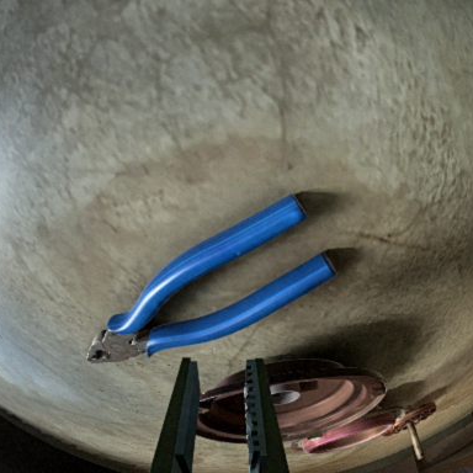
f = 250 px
* **TCP correction for the surface at (x=381, y=429) (m):** 0.257 to the right / 0.295 down
* **the surface at (x=141, y=341) offset from gripper (L/R) (m):** 0.058 to the left
* **gripper line to the surface at (x=198, y=246), vertical (wrist cam) (m):** 0.051 up
* **the blue handled pliers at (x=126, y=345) offset from the fingertips along pointing direction (m):** 0.050
* **axial distance tip to the surface at (x=198, y=246) (m):** 0.036
* **tool tip to the surface at (x=141, y=341) along axis (m):** 0.049
